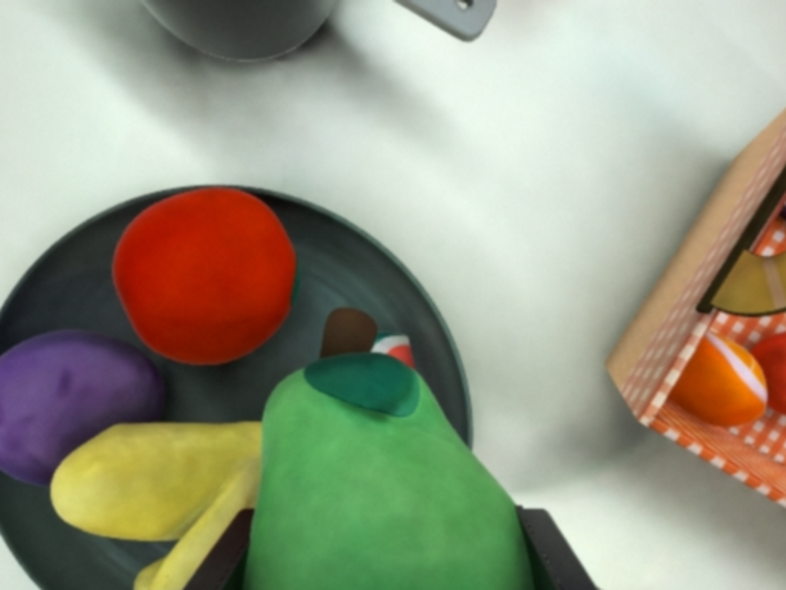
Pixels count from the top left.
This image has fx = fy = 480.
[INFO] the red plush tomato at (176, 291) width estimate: 73mm
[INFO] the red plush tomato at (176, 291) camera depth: 185mm
